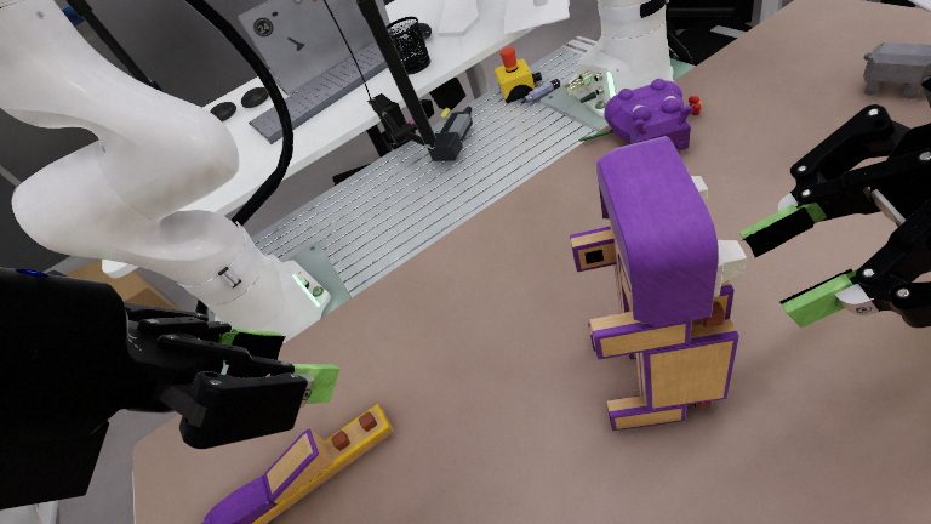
The longest side of the purple toy block @ (x=641, y=205) is approximately twelve centimetres.
The purple toy block @ (x=641, y=205) is roughly five centimetres across.
As for the grey toy animal @ (x=885, y=55) and the purple toy block @ (x=641, y=205), the farther away is the grey toy animal.
The mesh cup @ (x=424, y=61) appears at a camera distance of one hundred thirteen centimetres.
